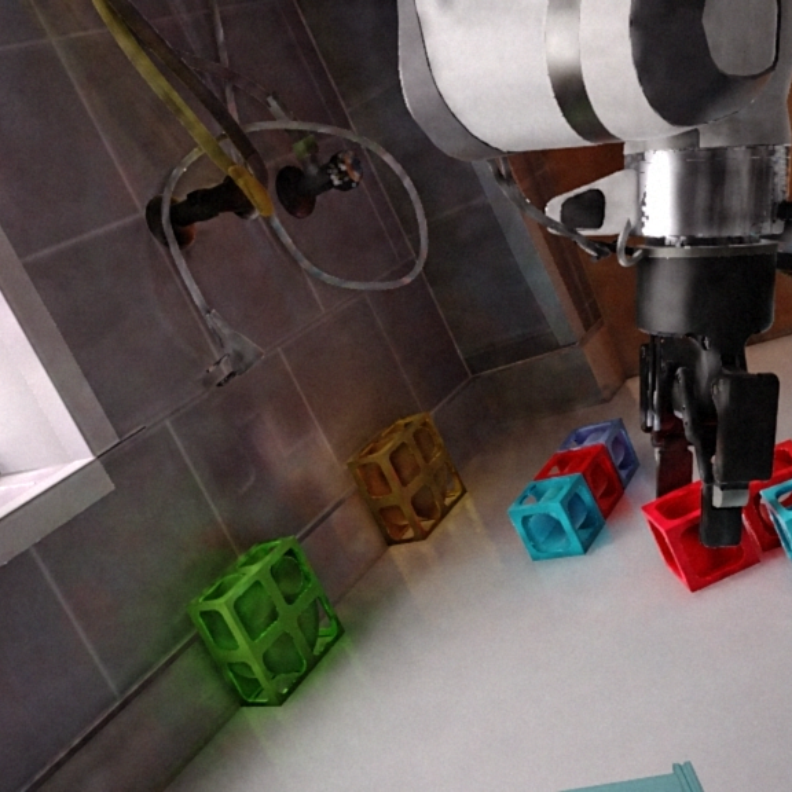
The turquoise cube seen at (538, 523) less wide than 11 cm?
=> Yep.
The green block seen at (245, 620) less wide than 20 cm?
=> Yep.
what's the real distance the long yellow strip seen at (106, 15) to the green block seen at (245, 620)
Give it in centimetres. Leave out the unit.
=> 48.3
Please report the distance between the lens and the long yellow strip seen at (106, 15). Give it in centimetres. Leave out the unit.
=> 74.0
